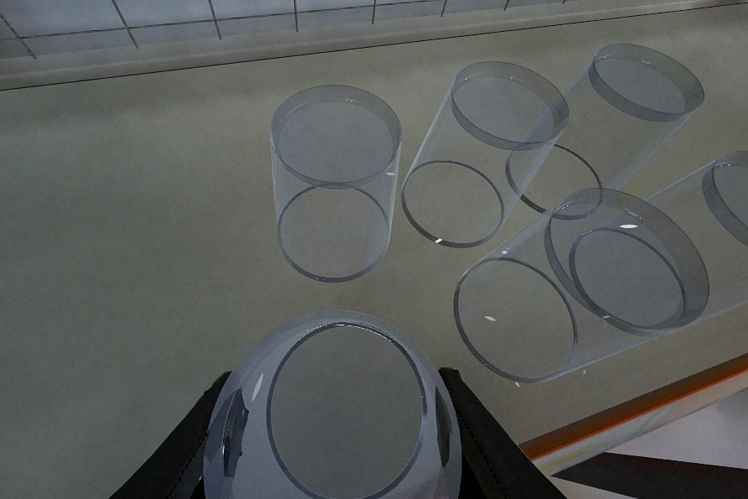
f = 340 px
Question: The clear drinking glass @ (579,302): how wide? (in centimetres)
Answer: Looks like 5.8cm.

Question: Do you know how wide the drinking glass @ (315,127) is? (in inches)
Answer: I'd estimate 2.1in.

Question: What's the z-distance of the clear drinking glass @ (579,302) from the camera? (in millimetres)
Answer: The depth is 110mm.

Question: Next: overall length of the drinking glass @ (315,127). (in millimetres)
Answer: Roughly 99mm at its longest.

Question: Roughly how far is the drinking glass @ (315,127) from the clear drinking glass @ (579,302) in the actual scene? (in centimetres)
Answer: Somewhere around 11.5cm.

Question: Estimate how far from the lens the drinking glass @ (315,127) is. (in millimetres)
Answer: That's 145mm.

